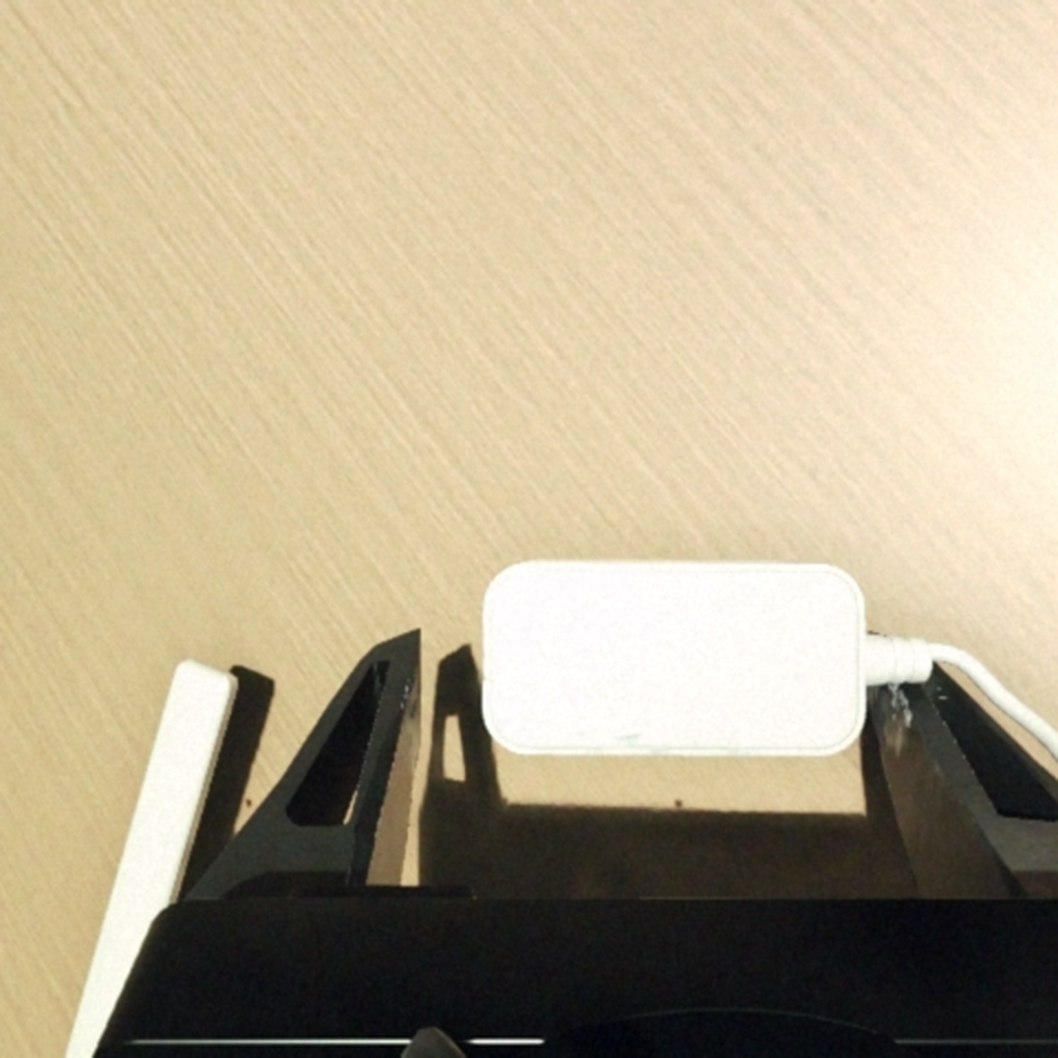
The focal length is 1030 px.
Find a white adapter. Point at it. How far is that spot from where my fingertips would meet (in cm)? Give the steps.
Where the fingertips would meet: at (644, 660), depth ≈ 17.6 cm
White adapter: at (655, 684), depth ≈ 15.0 cm
Ahead = object depth - fingertip depth = 15.0 - 17.6 = -2.6 cm
Right of the fingertips ≈ 0.0 cm
Down from the fingertips ≈ 0.0 cm
Total distance = sqrt(ahead^2 + right^2 + down^2) = sqrt((-2.6)^2 + 0.0^2 + 0.0^2) = 2.6 cm
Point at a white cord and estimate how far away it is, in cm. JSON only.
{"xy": [962, 657], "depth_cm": 15.5}
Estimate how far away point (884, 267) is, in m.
0.19
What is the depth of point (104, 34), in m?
0.25
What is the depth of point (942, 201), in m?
0.18
